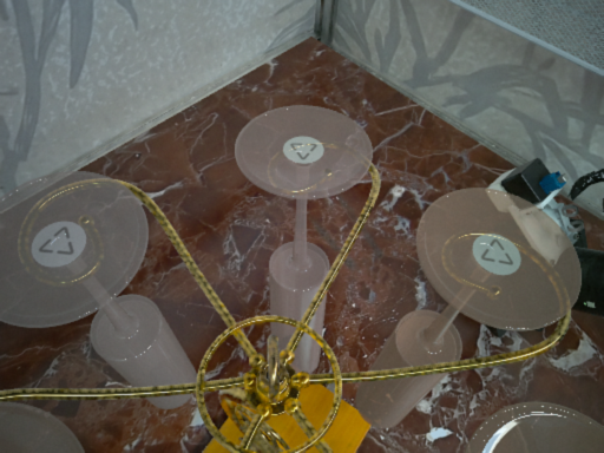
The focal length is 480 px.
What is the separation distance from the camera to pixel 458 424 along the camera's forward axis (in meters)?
0.49

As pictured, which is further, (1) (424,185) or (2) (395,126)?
(2) (395,126)

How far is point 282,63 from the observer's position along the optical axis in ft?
2.69

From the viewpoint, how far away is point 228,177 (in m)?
0.67

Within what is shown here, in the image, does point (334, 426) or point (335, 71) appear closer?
point (334, 426)

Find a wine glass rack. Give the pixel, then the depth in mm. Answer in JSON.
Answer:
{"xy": [268, 405], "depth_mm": 186}

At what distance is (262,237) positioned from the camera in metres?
0.61

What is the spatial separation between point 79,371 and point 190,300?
0.13 meters

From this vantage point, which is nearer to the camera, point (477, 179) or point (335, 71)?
point (477, 179)

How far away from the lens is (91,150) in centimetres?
70.7

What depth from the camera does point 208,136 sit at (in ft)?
2.33

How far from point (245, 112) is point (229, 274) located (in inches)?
11.22

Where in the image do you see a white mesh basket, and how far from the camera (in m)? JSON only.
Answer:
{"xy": [584, 61], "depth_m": 0.529}

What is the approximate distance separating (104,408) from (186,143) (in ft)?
1.23

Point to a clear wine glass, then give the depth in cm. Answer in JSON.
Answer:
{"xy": [86, 217], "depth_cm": 20.1}

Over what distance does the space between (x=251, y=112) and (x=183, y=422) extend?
458 mm

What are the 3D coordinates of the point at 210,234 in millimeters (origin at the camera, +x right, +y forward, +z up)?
(-116, 611, -10)

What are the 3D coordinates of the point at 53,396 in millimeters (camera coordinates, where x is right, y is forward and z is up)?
(-88, 170, -60)

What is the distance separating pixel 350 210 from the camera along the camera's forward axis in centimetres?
64.6

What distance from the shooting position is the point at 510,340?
0.55 meters
